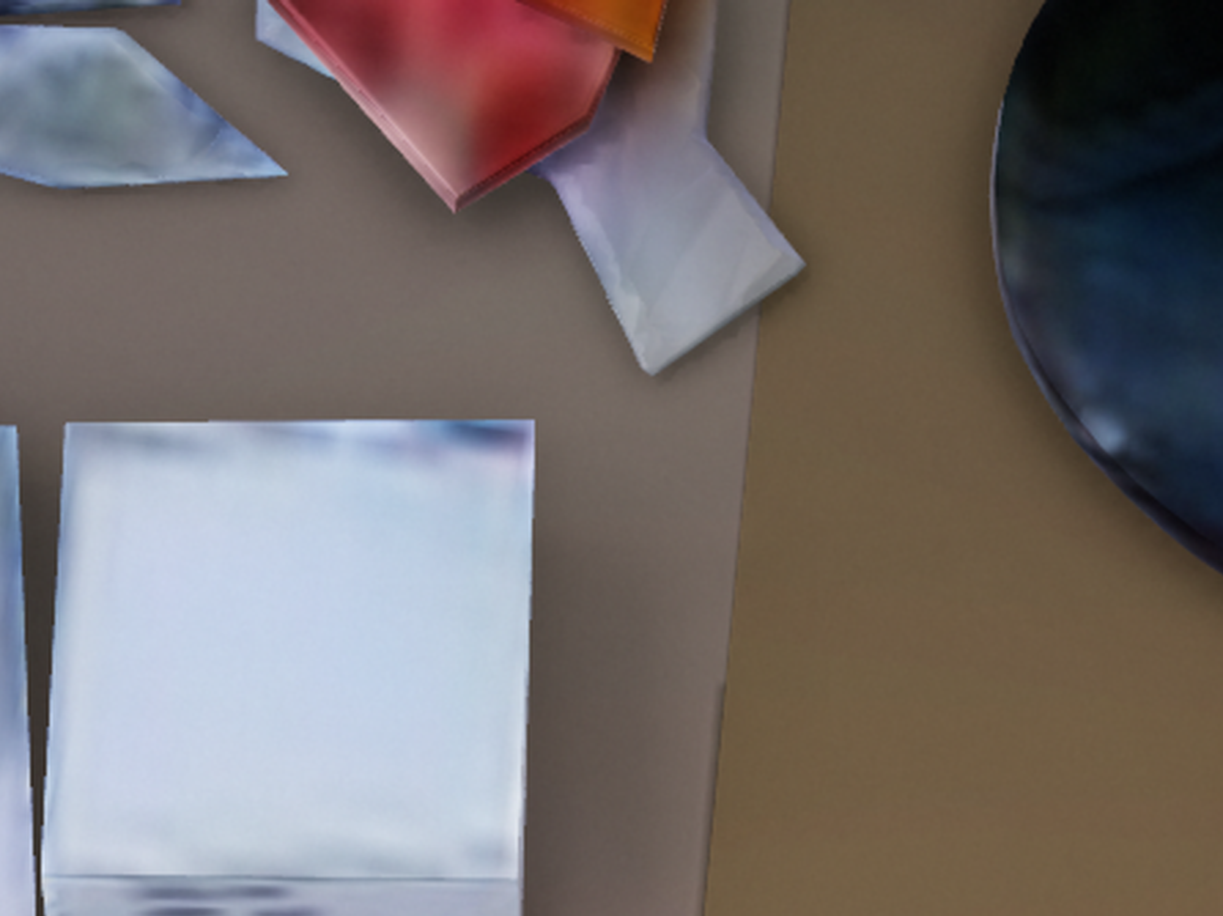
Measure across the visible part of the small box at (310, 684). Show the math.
True span ~ 9.0 cm
Opposite edges: (52, 678), (525, 690)
Span in pixels = sqrt((525 - 52)**2 + (690 - 678)**2) = 473 px
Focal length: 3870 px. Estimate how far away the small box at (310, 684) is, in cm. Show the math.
Distance = focal length * true span / span in pixels = 3870 * 9.0 / 473 = 73.6 cm
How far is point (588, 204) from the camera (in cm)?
82.6
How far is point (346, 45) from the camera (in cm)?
82.5
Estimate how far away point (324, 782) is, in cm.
72.6
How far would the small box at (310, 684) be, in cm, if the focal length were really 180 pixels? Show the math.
Distance = focal length * true span / span in pixels = 180 * 9.0 / 473 = 3.4 cm
